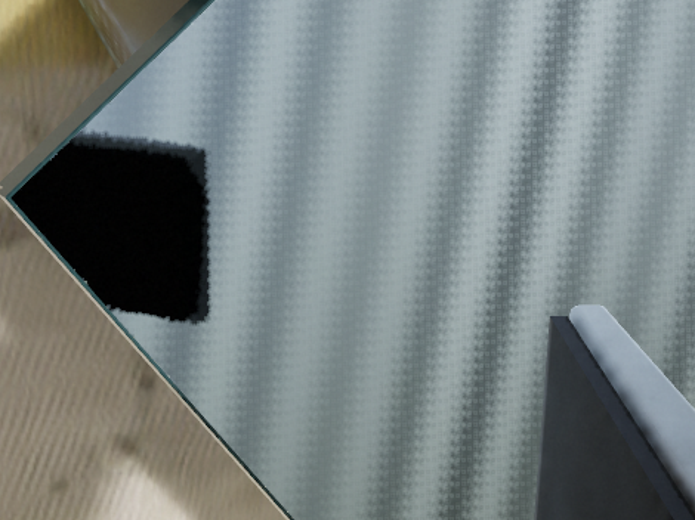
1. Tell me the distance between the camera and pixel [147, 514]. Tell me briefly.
From the lens, pixel [147, 514] is about 304 mm away.
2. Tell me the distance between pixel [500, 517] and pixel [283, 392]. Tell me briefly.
The estimated distance from pixel [283, 392] to pixel [500, 517] is 49 mm.
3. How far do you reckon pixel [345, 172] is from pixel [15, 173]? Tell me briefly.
Pixel [345, 172] and pixel [15, 173] are 46 mm apart.
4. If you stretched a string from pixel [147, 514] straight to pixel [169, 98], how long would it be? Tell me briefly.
Pixel [147, 514] and pixel [169, 98] sit about 132 mm from each other.
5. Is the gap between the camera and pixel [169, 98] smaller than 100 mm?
no
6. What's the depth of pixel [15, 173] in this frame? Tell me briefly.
The camera depth at pixel [15, 173] is 190 mm.
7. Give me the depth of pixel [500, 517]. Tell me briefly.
The camera sees pixel [500, 517] at a depth of 245 mm.
